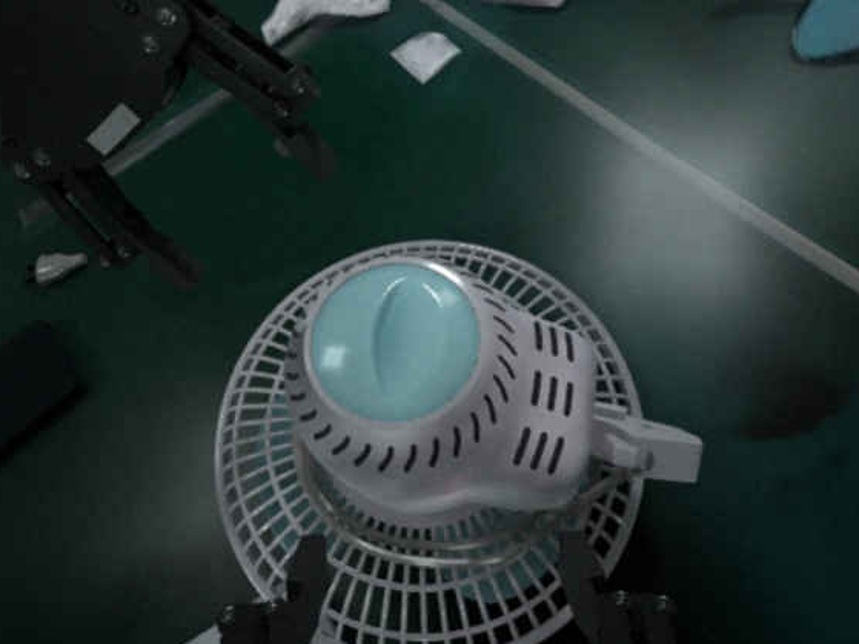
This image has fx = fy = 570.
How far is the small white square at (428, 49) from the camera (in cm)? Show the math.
Real size ≈ 4.2 cm
Endpoints: (405, 69), (444, 36)
Size in the image = √((444 − 405)² + (69 − 36)²) = 51 px
Depth = focal length × real size / size in the image = 570 × 4.2 / 51 = 46.9 cm
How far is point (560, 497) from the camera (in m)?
0.203
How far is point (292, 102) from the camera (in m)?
0.201
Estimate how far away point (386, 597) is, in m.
0.238
